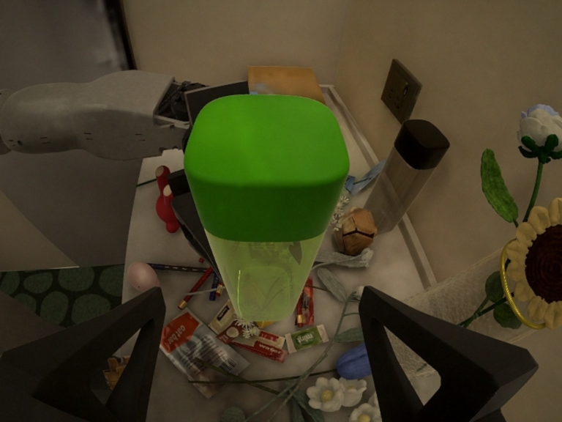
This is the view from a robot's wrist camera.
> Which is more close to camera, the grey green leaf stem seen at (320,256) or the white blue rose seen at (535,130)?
The white blue rose is the nearer one.
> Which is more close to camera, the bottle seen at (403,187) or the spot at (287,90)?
The bottle seen at (403,187) is the nearer one.
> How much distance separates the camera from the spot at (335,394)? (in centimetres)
Around 23.9 centimetres.
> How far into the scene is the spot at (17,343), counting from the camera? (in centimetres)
I'd estimate 23.4 centimetres.
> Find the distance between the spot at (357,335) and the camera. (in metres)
Depth: 0.309 metres.
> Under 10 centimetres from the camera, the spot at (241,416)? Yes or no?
No.
